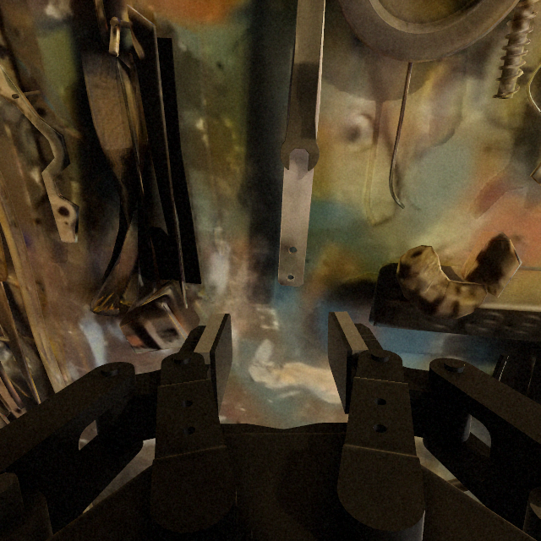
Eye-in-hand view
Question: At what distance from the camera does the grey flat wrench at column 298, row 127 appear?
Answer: 26 cm

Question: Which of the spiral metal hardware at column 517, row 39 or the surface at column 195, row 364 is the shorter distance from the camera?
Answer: The surface at column 195, row 364

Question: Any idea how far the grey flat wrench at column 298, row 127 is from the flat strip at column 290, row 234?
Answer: 8 cm

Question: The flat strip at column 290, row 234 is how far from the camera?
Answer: 30 cm

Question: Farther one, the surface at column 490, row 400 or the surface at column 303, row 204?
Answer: The surface at column 303, row 204

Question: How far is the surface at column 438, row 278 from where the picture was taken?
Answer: 27 cm

